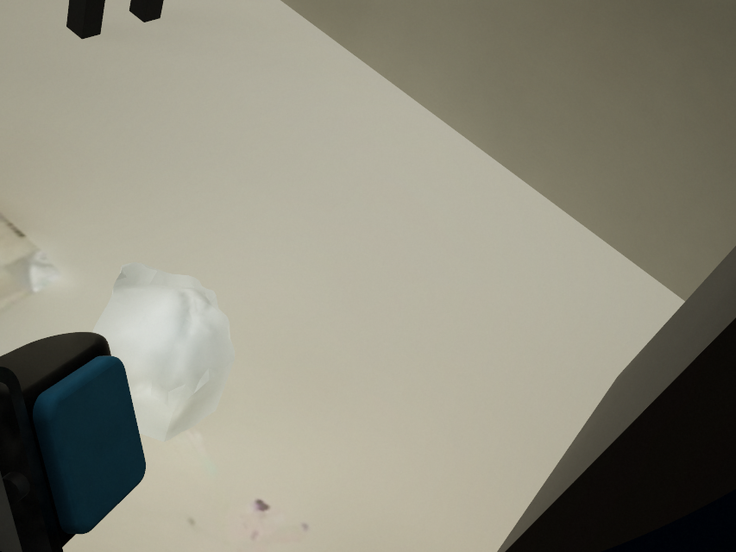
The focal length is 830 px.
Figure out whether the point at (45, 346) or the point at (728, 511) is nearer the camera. point at (728, 511)
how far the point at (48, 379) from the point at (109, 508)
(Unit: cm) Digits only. 2.2
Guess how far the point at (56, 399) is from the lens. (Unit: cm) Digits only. 11.3
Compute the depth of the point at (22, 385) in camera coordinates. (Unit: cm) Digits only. 11.5
